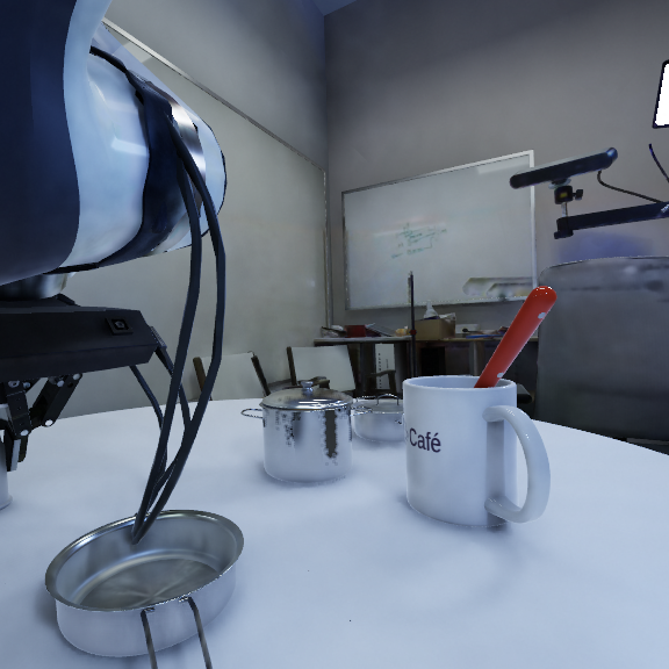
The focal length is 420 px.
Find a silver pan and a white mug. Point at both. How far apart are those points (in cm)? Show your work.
Silver pan: pixel (186, 546), depth: about 26.7 cm
White mug: pixel (461, 474), depth: about 29.1 cm
Offset across the image: about 19.0 cm
Depth offset = 29.1 - 26.7 = 2.4 cm
Distance = sqrt(offset across the image^2 + depth offset^2) = sqrt(19.0^2 + 2.4^2) = 19.2 cm
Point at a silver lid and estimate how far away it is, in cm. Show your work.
Pixel: (314, 400)
Edge pixels: (268, 394), (348, 394)
Size in pixels = 348 - 268 = 80 px
Real size: about 8.1 cm
Depth = focal length * real size / size in pixels = 420 * 8.1 / 80 = 42.5 cm
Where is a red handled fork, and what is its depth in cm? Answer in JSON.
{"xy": [510, 345], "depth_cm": 26.9}
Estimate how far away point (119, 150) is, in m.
0.164
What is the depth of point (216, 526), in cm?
25.8
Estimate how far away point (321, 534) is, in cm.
28.8
